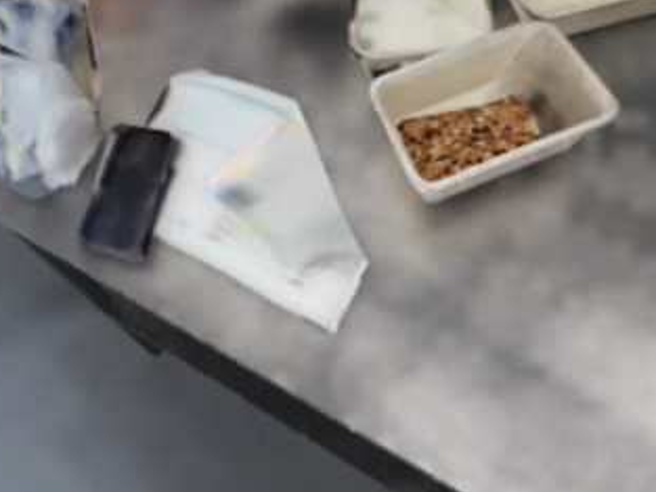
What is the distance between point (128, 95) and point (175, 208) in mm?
183

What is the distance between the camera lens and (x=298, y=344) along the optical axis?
1.276 feet

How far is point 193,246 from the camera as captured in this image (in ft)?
1.473

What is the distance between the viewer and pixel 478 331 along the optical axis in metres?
0.382

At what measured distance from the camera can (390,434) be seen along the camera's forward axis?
34.3 cm

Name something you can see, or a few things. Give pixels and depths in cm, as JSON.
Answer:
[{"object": "white food mixture", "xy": [449, 7], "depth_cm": 50.7}, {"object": "crumpled white bag", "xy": [24, 141], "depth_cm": 45.2}, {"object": "white paper sheets", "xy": [265, 208], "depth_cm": 46.5}]

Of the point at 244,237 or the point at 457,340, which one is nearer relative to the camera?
the point at 457,340

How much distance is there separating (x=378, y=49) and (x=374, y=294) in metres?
0.242

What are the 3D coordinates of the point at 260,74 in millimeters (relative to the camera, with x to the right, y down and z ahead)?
(-76, -179, 571)

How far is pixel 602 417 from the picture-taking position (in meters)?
0.339

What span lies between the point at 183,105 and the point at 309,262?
0.813 feet

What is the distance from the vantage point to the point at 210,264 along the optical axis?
436 mm

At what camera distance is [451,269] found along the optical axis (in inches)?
16.31

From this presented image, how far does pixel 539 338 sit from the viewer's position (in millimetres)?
375

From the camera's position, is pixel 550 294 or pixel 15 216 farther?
pixel 15 216

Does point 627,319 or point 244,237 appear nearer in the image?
point 627,319

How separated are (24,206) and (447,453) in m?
0.462

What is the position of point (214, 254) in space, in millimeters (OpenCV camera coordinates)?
(-102, 12, 442)
